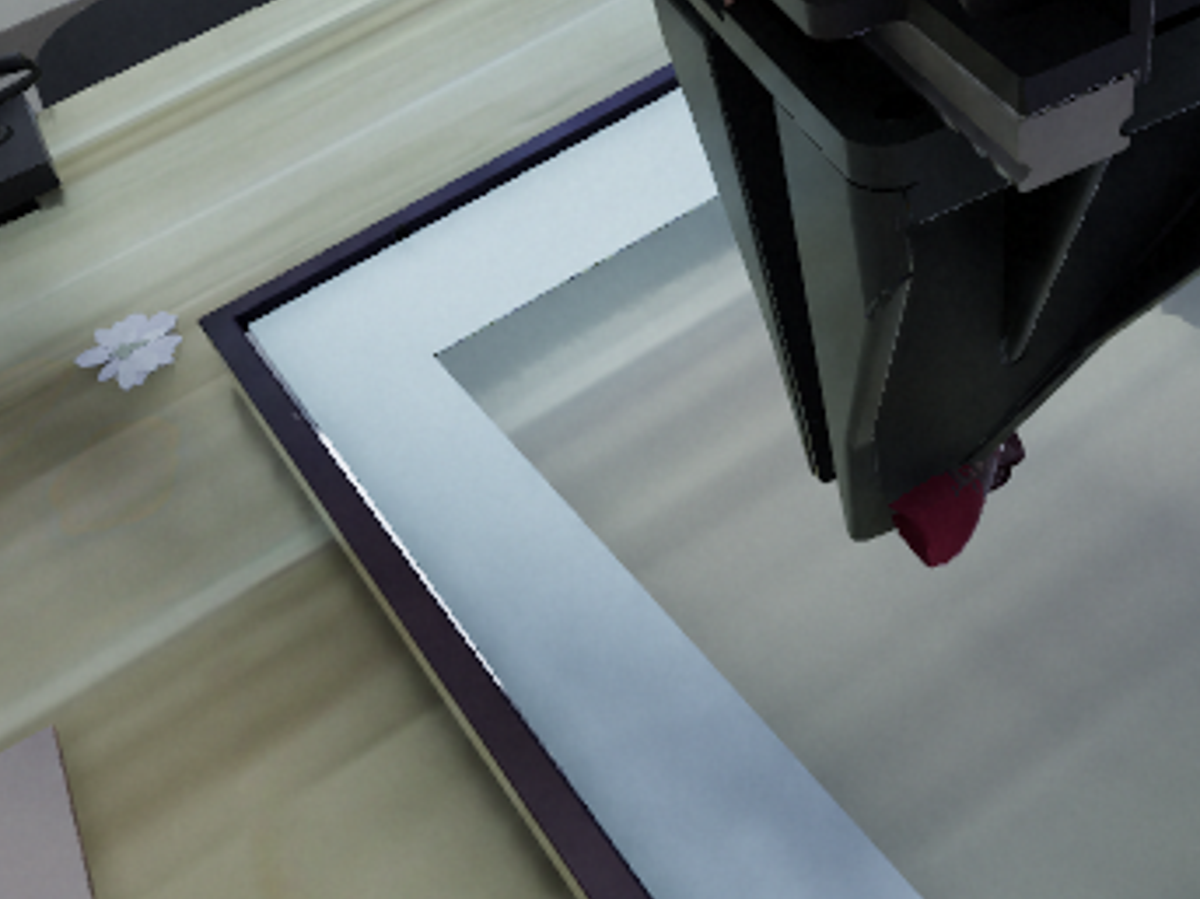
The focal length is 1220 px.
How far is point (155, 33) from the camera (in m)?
1.20
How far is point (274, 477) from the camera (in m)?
0.31
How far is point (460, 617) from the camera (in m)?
0.24
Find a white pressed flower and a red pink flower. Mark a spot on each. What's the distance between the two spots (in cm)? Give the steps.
White pressed flower: at (120, 348), depth: about 36.6 cm
Red pink flower: at (939, 533), depth: about 16.8 cm
Difference across the image: about 18.4 cm
Depth difference = 36.6 - 16.8 = 19.8 cm
Total distance = sqrt(difference across the image^2 + depth difference^2) = sqrt(18.4^2 + 19.8^2) = 27.0 cm
